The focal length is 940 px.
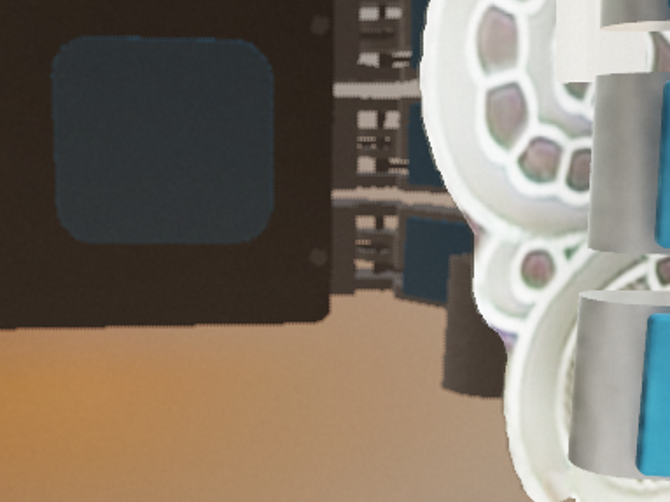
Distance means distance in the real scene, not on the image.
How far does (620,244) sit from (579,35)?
3.3 centimetres

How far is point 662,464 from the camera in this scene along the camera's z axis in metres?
0.125

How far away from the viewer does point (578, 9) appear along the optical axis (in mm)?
139

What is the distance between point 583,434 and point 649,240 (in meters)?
0.028

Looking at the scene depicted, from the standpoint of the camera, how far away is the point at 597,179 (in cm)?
13.1

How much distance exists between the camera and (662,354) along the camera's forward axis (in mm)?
123

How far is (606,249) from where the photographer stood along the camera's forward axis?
5.11 inches

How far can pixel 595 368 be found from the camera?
0.129 m

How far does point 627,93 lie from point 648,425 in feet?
0.146

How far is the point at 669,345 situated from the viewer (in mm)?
123

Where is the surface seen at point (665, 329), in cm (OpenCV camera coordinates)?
(4.4, 1.0, 12.3)

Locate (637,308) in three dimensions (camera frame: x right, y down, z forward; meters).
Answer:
(0.041, 0.008, 0.125)

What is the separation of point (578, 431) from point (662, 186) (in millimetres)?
36

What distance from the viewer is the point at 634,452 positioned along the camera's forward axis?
12.7 centimetres

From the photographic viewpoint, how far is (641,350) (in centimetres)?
12.6

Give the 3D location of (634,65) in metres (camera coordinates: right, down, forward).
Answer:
(0.044, -0.027, 0.139)

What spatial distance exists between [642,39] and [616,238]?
3.2 centimetres
